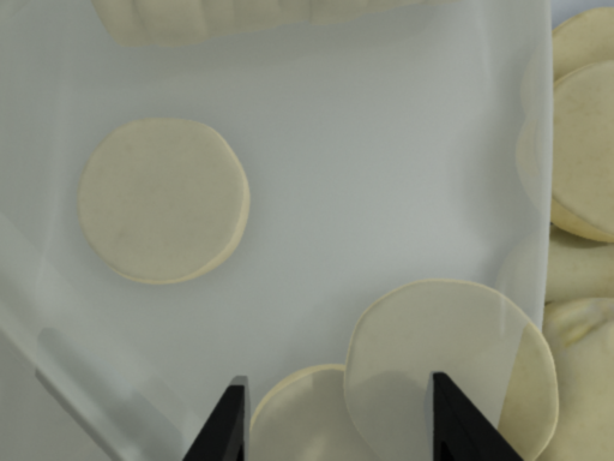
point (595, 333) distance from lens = 12.4 centimeters
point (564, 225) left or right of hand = Right
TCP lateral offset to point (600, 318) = Right by 7.1 centimeters
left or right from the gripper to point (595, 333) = Right
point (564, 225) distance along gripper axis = 4.0 centimeters
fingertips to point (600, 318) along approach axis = 1.7 centimeters
